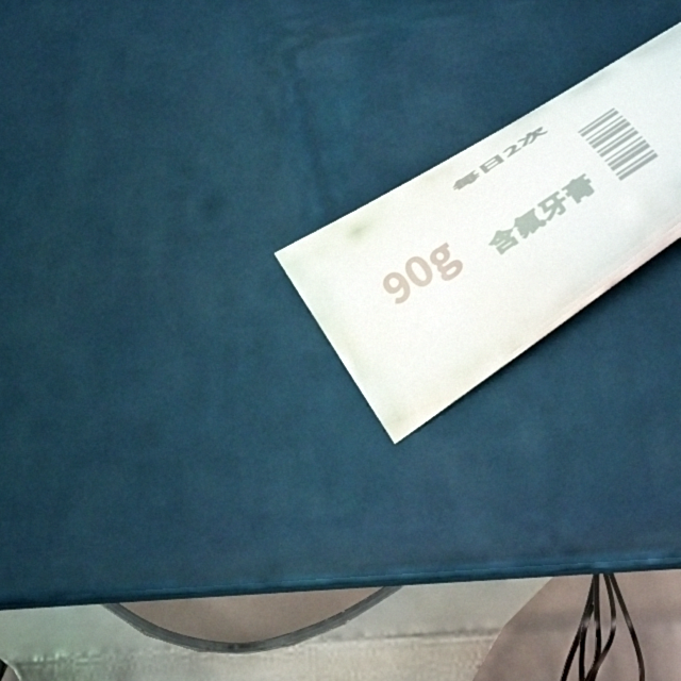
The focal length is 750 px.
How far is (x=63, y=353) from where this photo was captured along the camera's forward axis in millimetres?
174

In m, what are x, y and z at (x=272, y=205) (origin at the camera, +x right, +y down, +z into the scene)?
(-0.016, -0.033, 0.182)

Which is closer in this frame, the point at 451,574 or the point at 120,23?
the point at 451,574

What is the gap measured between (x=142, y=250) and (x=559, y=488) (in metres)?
0.109

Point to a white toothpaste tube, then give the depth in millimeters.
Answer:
(420, 303), 163 millimeters

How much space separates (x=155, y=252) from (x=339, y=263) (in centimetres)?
4.5

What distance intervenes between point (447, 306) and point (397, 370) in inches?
0.68

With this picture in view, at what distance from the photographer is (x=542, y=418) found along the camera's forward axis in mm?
157

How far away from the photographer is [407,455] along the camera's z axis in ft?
0.515

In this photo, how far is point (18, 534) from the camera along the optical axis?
0.523 ft

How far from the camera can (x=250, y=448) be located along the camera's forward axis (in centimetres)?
16.1

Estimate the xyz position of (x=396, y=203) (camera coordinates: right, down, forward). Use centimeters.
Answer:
(1.3, -3.1, 17.1)

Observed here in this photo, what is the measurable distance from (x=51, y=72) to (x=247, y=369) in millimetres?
105

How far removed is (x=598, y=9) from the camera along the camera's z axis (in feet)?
0.635

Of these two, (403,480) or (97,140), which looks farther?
(97,140)

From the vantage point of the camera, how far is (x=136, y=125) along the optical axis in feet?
0.642

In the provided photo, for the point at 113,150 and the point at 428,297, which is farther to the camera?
the point at 113,150

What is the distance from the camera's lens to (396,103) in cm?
18.9
